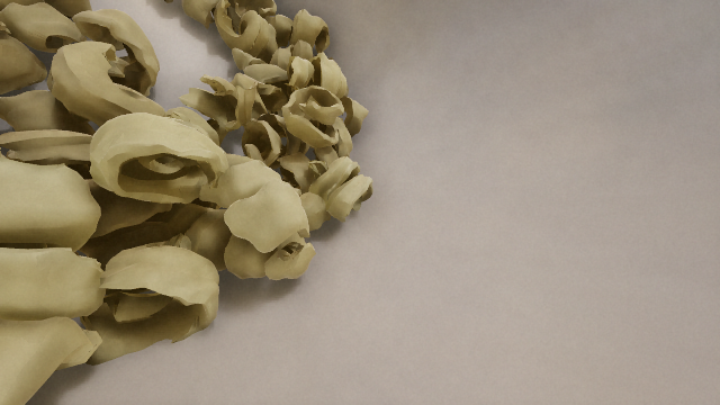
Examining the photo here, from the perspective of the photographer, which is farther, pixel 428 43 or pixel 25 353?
pixel 428 43

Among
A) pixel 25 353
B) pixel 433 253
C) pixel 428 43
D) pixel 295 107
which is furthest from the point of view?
pixel 428 43

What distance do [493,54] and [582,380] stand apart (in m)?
0.097

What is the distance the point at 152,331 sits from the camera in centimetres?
4.1

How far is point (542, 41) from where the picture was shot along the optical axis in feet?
0.233

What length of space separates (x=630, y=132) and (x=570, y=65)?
30mm

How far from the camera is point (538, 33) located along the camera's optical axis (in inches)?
2.86

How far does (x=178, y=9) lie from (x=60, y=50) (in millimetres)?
71

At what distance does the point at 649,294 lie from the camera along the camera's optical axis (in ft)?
0.092

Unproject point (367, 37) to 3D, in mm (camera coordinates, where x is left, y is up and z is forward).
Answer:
(-4, 84, 109)

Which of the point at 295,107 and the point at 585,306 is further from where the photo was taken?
the point at 295,107

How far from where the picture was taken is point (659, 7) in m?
0.056

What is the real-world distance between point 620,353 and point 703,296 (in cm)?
1.3

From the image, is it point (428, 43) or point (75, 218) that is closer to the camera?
point (75, 218)

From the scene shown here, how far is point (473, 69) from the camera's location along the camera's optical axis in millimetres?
83

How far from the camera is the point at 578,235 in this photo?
0.125 ft

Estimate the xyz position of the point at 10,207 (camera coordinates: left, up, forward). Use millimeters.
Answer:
(43, -1, 26)

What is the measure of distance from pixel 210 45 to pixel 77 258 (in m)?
0.102

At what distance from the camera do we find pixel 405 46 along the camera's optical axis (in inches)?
3.98

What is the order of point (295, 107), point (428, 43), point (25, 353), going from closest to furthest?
point (25, 353)
point (295, 107)
point (428, 43)

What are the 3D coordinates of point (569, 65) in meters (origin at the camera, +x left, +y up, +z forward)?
(-0.063, 0.041, 0.064)

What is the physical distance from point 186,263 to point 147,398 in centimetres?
1.9

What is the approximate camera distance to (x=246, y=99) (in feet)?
0.201
